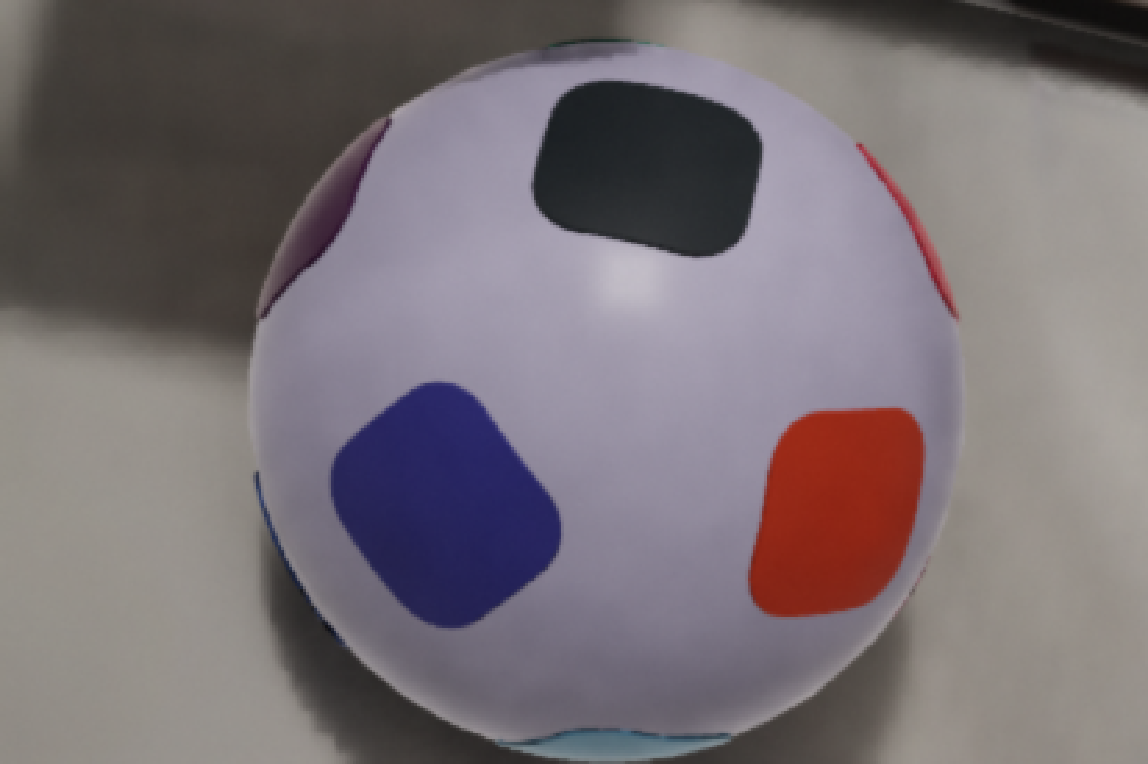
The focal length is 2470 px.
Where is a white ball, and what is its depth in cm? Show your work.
Position in the image: (618, 493)
Edges: (250, 400), (964, 400)
Apparent span = 964 - 250 = 714 px
Real span ≈ 6.3 cm
Depth = focal length * real span / apparent span = 2470 * 6.3 / 714 = 21.8 cm
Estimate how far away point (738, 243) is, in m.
0.206
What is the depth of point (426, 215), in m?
0.208
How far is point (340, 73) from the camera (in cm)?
28.8
